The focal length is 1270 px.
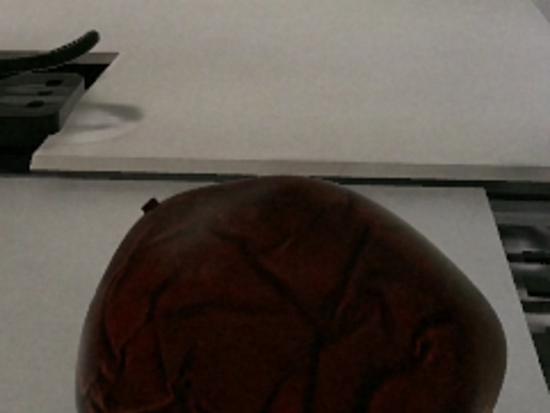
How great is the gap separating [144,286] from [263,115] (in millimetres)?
247

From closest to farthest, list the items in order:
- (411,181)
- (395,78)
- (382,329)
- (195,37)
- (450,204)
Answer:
(382,329) → (450,204) → (411,181) → (395,78) → (195,37)

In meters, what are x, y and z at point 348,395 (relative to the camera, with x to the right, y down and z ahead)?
(0.011, 0.029, 0.194)

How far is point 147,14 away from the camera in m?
0.594

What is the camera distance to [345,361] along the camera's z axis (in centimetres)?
19.5

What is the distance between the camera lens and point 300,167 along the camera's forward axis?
405 mm

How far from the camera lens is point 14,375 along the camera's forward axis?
29.6cm

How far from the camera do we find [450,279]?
209 millimetres

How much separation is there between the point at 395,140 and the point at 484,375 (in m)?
0.223

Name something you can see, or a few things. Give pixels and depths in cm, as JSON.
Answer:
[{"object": "dark apple", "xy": [206, 384], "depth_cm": 19.7}]

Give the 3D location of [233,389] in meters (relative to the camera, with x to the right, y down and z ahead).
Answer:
(-0.006, 0.028, 0.196)

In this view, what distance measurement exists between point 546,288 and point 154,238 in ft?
0.586

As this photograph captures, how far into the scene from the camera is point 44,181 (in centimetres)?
41.8

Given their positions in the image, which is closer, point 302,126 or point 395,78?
point 302,126

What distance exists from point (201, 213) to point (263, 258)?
0.058ft

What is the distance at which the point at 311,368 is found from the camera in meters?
0.194

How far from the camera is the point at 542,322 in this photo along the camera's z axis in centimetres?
35.1

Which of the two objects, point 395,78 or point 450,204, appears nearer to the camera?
point 450,204
